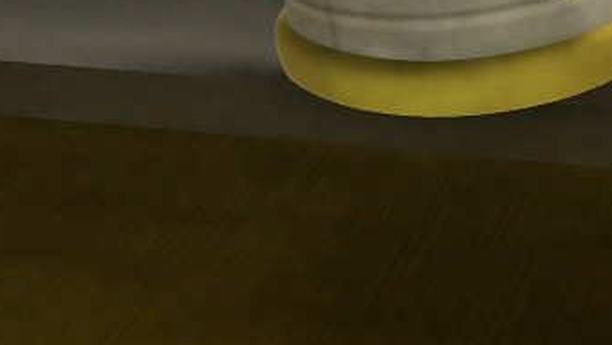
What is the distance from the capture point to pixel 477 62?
33.5cm

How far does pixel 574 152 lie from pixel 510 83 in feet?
0.155

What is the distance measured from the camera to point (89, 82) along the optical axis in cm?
41.1

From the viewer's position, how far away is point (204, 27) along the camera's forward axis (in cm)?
42.8

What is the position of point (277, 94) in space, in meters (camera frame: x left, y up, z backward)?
(0.007, 0.018, -0.396)

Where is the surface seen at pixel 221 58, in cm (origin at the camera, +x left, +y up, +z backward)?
(2.0, 2.7, -41.0)

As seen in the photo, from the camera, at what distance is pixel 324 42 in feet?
1.141

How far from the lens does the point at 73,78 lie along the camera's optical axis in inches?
16.24

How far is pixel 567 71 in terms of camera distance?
1.120ft

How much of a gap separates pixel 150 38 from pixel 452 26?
0.364 feet

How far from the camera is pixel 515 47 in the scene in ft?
1.109

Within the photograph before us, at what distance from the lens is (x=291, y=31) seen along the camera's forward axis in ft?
1.172

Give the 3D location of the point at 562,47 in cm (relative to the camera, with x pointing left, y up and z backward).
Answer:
(-5.0, 2.4, -34.0)

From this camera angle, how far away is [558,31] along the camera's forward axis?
0.342m
